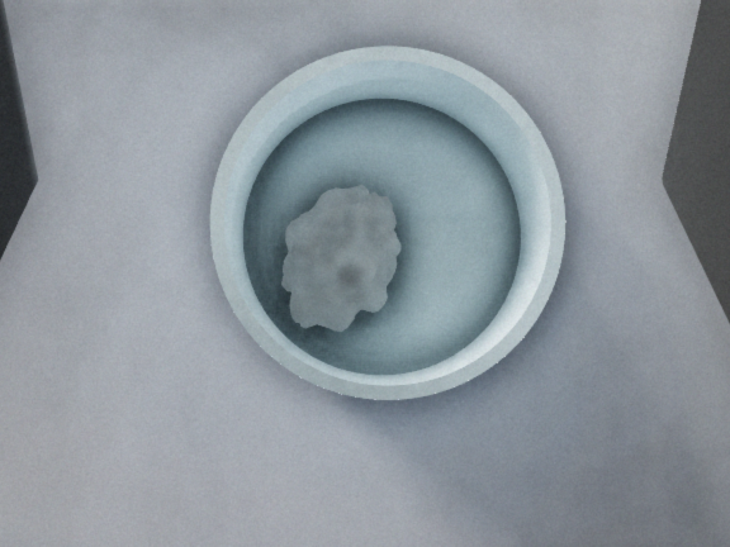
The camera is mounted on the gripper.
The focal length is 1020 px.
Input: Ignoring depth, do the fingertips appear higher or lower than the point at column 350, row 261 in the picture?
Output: The fingertips are higher in the picture.
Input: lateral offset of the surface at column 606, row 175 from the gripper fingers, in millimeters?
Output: Approximately 32 millimeters right.
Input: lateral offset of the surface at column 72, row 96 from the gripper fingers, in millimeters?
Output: Approximately 36 millimeters left.
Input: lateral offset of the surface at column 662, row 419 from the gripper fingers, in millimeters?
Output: Approximately 39 millimeters right.
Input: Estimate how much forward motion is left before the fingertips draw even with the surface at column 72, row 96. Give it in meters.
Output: Still 0.03 meters.
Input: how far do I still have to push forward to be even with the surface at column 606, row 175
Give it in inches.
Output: Something like 1 inch.
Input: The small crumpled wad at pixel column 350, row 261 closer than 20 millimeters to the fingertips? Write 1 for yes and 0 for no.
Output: 0
